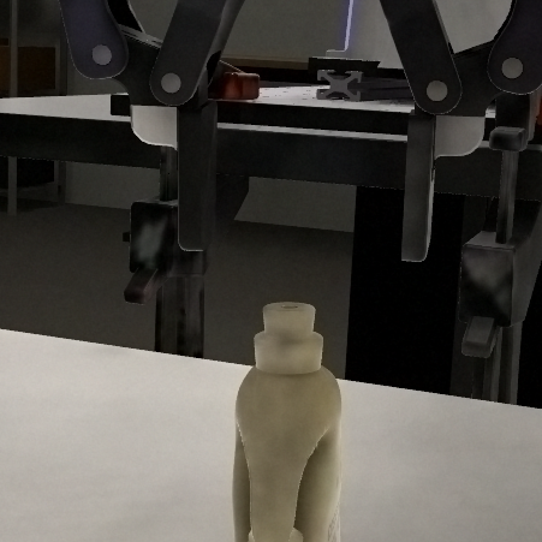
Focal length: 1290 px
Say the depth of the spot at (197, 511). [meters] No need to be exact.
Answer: 0.45 metres
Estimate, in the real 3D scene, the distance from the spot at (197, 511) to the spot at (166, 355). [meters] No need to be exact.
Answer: 0.22 metres
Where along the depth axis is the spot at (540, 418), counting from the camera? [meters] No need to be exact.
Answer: 0.58 metres
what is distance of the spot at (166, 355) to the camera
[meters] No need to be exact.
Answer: 0.66 metres
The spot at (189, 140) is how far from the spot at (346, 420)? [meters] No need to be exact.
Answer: 0.26 metres
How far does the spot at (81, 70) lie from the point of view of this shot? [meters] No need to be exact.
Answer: 0.33 metres
